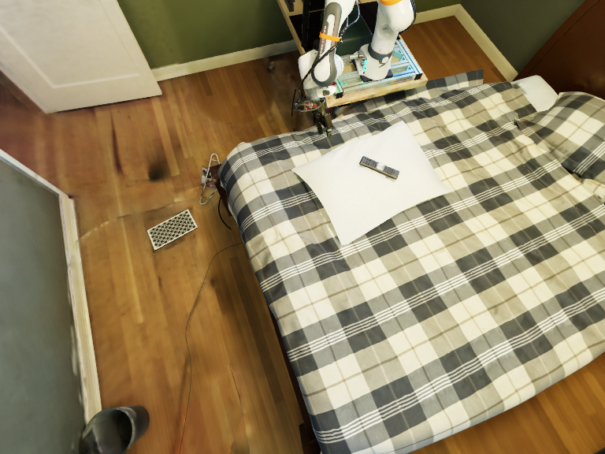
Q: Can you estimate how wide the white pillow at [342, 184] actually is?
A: Around 0.43 m.
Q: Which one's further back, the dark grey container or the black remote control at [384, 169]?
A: The dark grey container.
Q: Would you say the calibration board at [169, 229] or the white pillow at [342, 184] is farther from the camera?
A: The calibration board.
